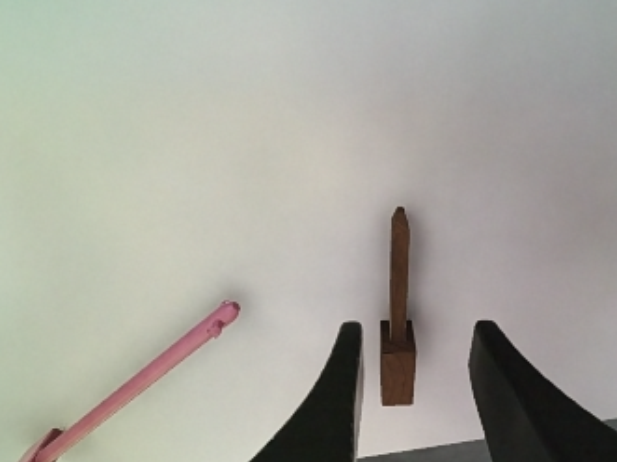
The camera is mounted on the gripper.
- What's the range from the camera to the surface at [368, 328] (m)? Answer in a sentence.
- The picture puts the surface at [368, 328] at a depth of 0.157 metres.
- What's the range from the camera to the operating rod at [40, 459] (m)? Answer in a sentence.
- The picture puts the operating rod at [40, 459] at a depth of 0.200 metres.
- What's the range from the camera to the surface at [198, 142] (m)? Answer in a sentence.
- The picture puts the surface at [198, 142] at a depth of 0.128 metres.
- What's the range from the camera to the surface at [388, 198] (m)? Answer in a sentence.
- The picture puts the surface at [388, 198] at a depth of 0.127 metres.
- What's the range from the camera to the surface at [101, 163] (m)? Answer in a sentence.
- The picture puts the surface at [101, 163] at a depth of 0.137 metres.
